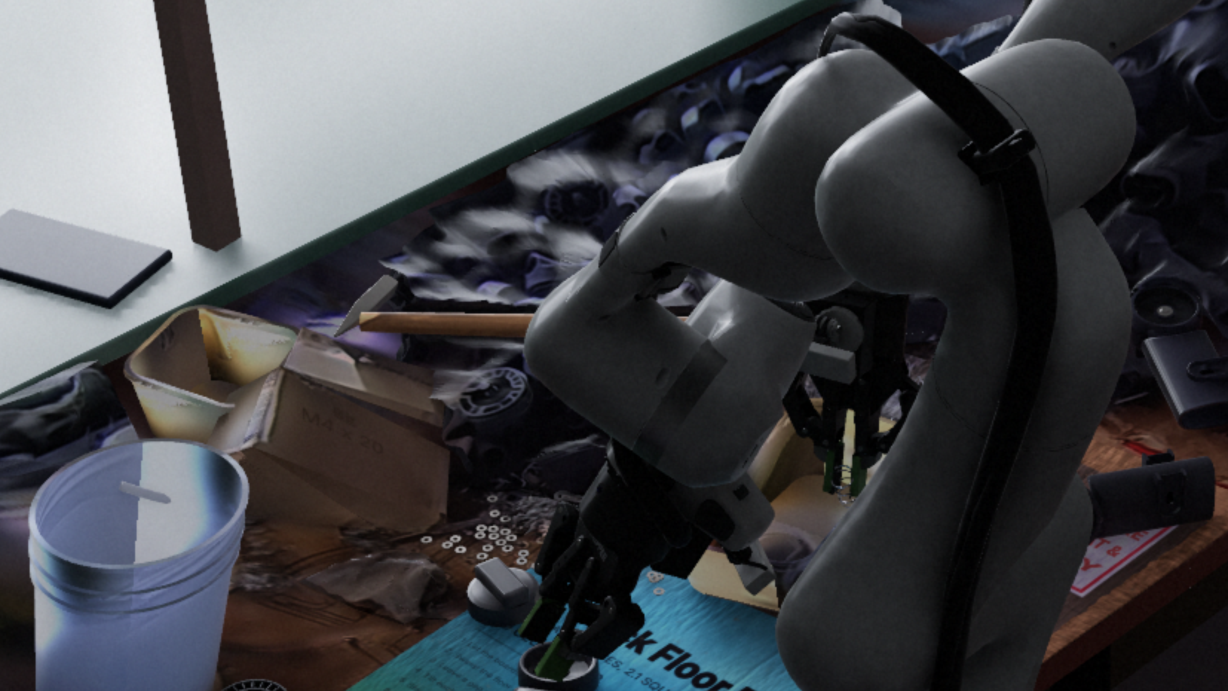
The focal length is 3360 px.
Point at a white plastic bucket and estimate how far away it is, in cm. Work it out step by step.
Pixel: (156, 552)
Edges: (34, 596), (226, 596)
Apparent size = 226 - 34 = 192 px
True size ≈ 15.3 cm
Depth = focal length * true size / apparent size = 3360 * 15.3 / 192 = 267.8 cm
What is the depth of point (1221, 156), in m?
3.141
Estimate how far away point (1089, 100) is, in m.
2.023
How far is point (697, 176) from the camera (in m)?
2.215
